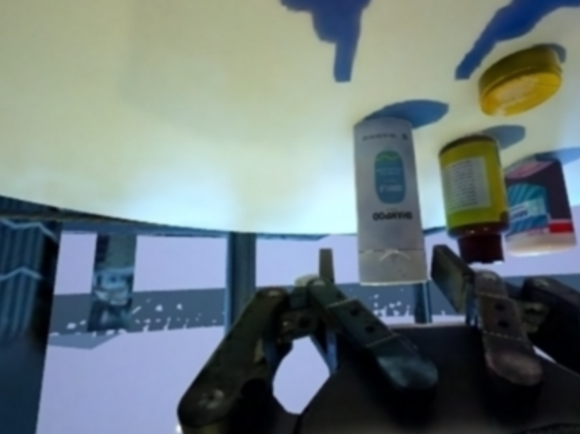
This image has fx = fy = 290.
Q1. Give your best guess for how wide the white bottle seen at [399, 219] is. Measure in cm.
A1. about 4.5 centimeters

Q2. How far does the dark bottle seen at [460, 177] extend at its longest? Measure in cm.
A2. about 10.5 centimeters

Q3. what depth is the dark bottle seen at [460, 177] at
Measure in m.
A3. about 0.235 meters

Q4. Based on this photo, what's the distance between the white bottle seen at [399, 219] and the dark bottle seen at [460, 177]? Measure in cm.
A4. about 8.2 centimeters

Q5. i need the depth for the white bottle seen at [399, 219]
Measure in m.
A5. about 0.194 meters

